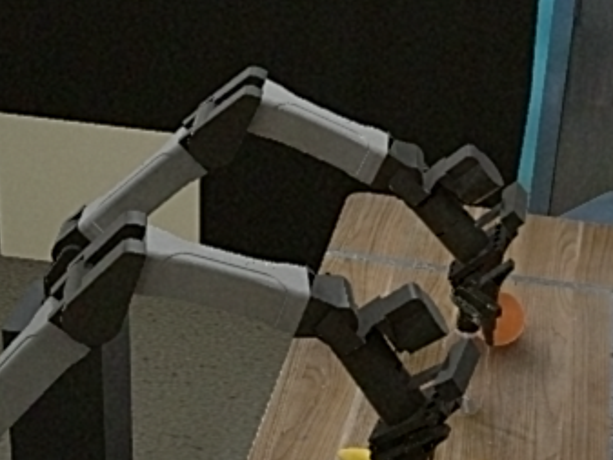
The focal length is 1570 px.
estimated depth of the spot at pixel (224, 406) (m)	3.57
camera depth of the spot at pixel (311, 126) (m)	2.07
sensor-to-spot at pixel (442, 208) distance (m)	2.11
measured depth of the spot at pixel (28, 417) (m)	2.27
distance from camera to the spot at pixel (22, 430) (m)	2.28
